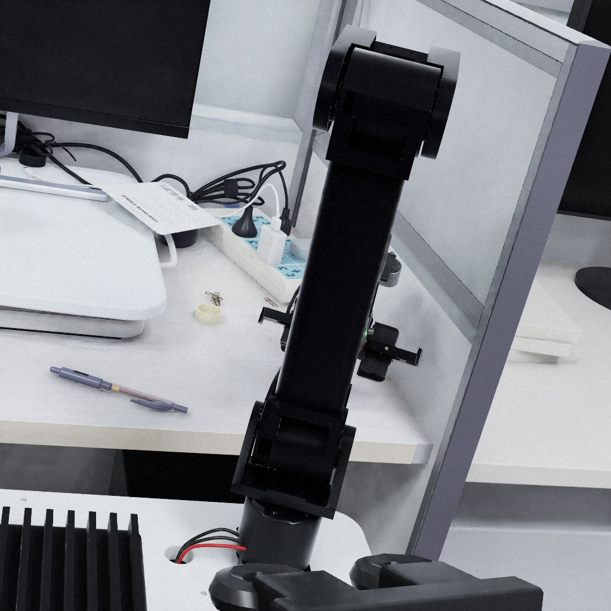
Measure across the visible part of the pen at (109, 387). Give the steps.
Actual size: about 14.4 cm
Edges: (50, 369), (187, 412)
Apparent size = sqrt((187 - 50)^2 + (412 - 369)^2) = 144 px
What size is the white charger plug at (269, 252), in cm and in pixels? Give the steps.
Actual size: about 4.4 cm
Edges: (267, 264), (274, 231)
Apparent size = sqrt((274 - 267)^2 + (264 - 231)^2) = 34 px
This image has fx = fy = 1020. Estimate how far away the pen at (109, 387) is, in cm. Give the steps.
Depth = focal length * actual size / apparent size = 1020 * 14.4 / 144 = 102.0 cm
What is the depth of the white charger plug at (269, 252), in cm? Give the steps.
Depth = focal length * actual size / apparent size = 1020 * 4.4 / 34 = 132.0 cm
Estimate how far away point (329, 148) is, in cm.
66.6
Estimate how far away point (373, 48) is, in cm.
74.2
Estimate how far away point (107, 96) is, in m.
1.322
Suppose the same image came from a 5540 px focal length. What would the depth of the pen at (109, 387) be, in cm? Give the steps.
Depth = focal length * actual size / apparent size = 5540 * 14.4 / 144 = 554.0 cm
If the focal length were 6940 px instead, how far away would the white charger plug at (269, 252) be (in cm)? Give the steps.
Depth = focal length * actual size / apparent size = 6940 * 4.4 / 34 = 898.1 cm
